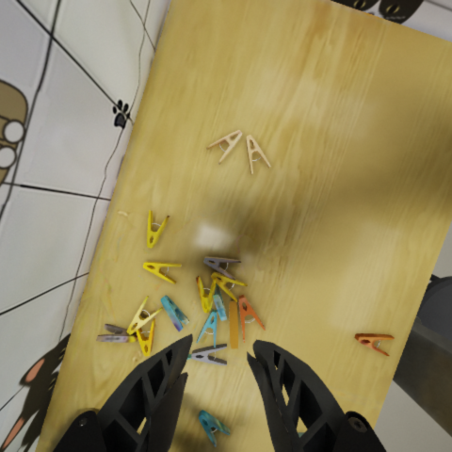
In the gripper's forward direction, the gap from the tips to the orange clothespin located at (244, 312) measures sixteen centimetres.
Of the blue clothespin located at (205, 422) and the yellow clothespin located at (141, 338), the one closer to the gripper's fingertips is the yellow clothespin.
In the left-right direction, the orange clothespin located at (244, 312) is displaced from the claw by three centimetres to the right.
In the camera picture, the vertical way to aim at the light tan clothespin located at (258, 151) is up.
